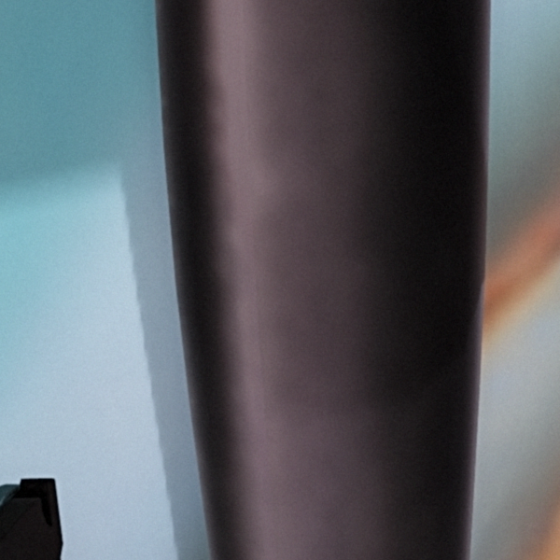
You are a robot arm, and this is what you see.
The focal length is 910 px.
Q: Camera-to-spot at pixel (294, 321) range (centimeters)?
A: Along the camera's viewing axis, the spot at pixel (294, 321) is 10.8 cm out.
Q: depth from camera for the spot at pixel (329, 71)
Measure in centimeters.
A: The spot at pixel (329, 71) lies at roughly 9.5 cm from the camera.
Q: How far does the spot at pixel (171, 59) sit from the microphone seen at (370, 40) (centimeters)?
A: Between the microphone seen at (370, 40) and the spot at pixel (171, 59), the distance is 2.5 cm.
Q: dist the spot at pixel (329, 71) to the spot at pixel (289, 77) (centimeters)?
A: The spot at pixel (289, 77) lies at a distance from the spot at pixel (329, 71) of about 0.4 cm.
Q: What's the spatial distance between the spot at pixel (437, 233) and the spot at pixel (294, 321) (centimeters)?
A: Measured point to point, the spot at pixel (437, 233) and the spot at pixel (294, 321) are 2.0 cm apart.
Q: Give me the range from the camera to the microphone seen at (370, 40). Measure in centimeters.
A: The depth of the microphone seen at (370, 40) is 9.5 cm.
